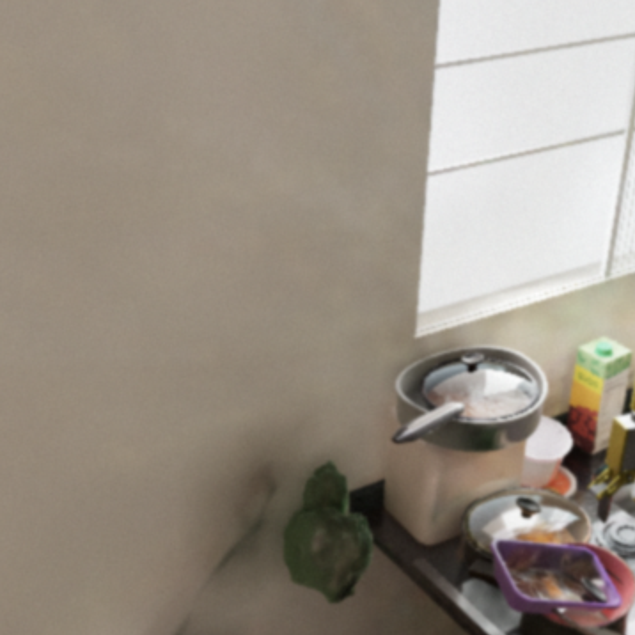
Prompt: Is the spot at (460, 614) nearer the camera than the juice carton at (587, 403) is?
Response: yep

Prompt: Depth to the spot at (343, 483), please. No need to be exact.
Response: 2.1 m

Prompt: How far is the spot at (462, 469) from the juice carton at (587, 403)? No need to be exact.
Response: 0.4 m

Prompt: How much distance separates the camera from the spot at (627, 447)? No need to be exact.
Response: 2.0 m

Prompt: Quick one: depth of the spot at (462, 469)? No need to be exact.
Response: 2.0 m

